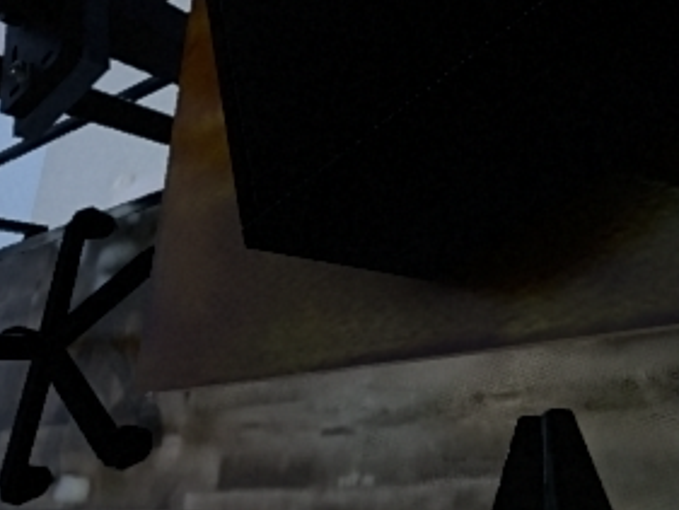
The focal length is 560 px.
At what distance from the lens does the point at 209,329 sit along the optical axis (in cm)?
25.8

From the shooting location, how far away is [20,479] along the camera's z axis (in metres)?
1.810

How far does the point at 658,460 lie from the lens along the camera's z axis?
0.747 meters

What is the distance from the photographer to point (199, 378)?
0.256 metres

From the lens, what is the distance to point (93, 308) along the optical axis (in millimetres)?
1655

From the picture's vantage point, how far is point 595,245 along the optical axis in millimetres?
141

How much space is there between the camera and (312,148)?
0.126 m

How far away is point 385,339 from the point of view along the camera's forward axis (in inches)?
7.53
